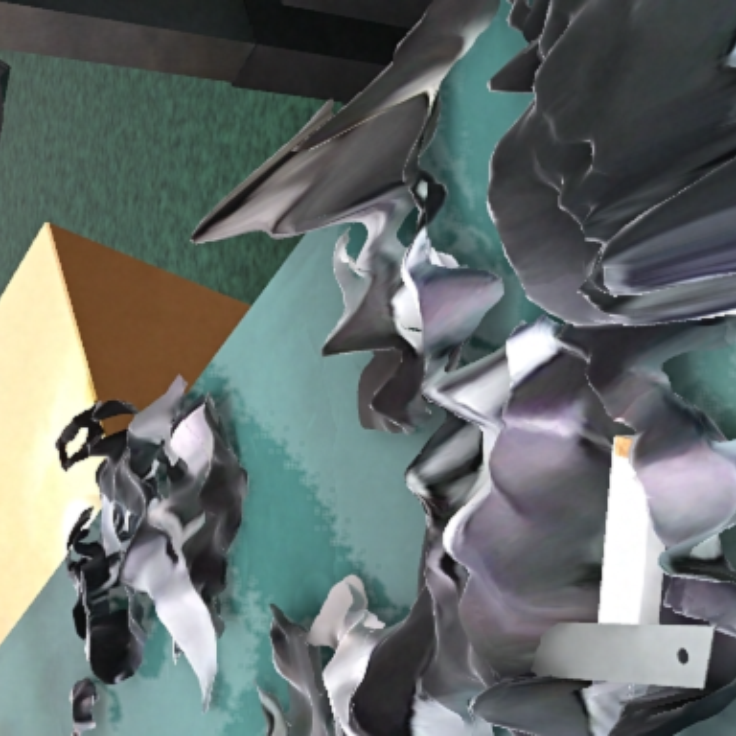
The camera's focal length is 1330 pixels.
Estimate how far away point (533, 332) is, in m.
0.444
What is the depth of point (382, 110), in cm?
50.9
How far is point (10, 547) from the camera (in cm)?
150.5
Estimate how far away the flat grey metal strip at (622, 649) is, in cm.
40.6
